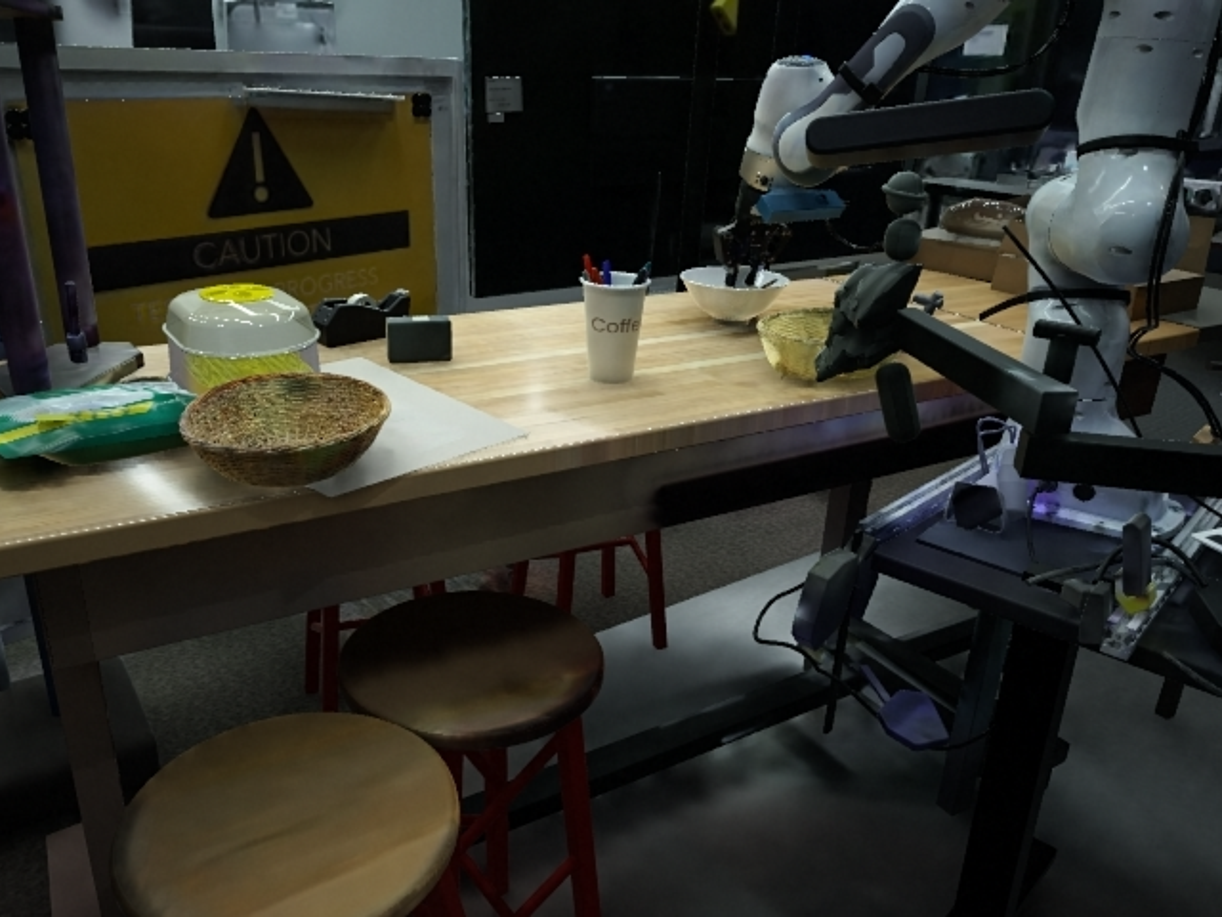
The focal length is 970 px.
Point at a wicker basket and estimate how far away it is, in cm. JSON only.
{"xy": [308, 400], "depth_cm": 107.3}
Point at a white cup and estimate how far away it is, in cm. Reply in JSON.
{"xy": [606, 331], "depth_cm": 124.6}
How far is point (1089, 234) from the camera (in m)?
1.028
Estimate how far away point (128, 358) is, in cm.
127.1
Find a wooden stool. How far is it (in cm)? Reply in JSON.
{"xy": [495, 671], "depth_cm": 121.8}
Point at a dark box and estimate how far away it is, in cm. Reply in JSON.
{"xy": [426, 341], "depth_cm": 133.5}
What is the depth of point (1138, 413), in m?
1.681
